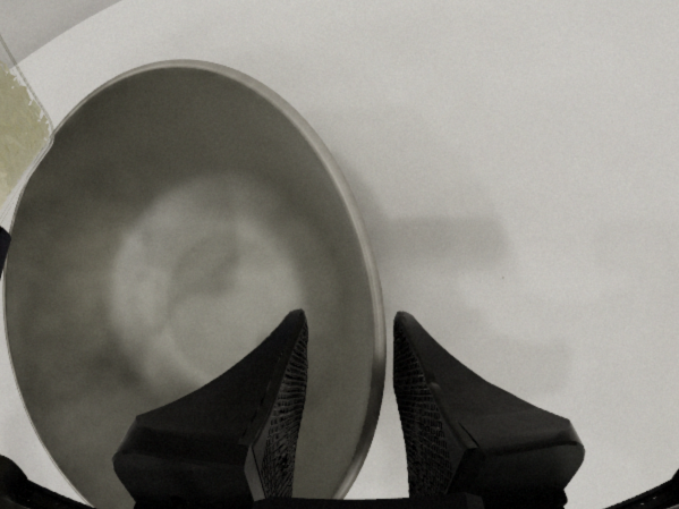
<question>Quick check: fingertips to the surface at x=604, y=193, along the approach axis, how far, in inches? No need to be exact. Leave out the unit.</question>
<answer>2</answer>
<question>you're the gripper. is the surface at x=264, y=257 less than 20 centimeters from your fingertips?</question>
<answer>Yes.</answer>
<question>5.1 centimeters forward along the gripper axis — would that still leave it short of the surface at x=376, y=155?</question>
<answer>Yes.</answer>
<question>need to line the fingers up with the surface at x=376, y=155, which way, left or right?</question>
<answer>right</answer>
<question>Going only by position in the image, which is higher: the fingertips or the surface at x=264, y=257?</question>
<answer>The surface at x=264, y=257.</answer>
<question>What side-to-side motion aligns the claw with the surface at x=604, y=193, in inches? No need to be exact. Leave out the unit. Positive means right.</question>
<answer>5</answer>
